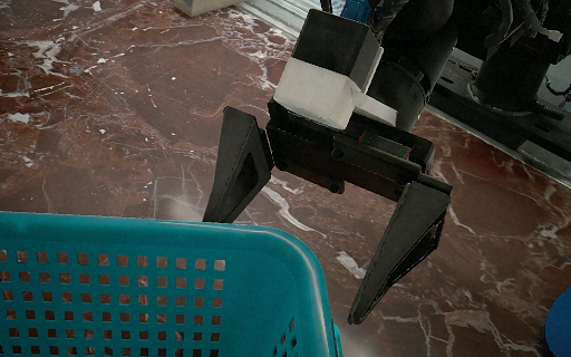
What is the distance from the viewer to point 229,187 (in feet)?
1.103

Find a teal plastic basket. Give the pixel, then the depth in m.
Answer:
(270, 280), 0.322 m

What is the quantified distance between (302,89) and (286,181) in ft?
0.838

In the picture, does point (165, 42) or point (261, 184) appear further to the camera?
point (165, 42)

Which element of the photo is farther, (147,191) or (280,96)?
(147,191)

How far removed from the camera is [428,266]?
0.455 meters

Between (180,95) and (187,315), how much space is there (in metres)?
0.310

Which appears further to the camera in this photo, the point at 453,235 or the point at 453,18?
the point at 453,235

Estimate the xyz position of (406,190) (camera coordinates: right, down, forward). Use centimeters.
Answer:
(6.3, 0.6, 30.2)

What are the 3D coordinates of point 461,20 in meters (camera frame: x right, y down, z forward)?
(0.117, -0.105, 0.385)

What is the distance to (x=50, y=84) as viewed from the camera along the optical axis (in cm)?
58.1

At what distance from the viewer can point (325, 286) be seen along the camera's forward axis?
0.297 m

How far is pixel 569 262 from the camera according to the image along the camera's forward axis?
476 millimetres

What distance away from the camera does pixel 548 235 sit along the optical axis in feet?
1.631

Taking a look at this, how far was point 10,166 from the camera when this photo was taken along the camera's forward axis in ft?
1.590

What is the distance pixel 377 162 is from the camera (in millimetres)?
319

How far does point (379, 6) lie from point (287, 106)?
63 mm

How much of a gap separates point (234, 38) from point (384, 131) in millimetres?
417
